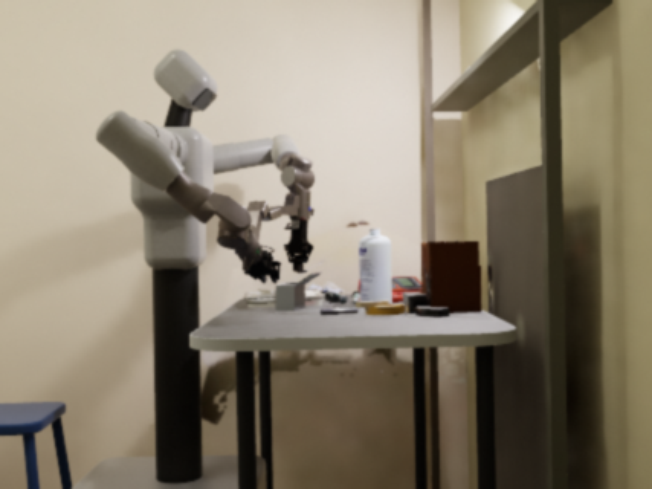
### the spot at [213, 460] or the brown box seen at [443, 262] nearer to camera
The brown box seen at [443, 262] is in front.

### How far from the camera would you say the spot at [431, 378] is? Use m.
Somewhere near 2.83 meters.

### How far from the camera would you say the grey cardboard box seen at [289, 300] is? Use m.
I'd estimate 2.17 meters.

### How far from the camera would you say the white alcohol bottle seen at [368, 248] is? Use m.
Around 2.20 meters.

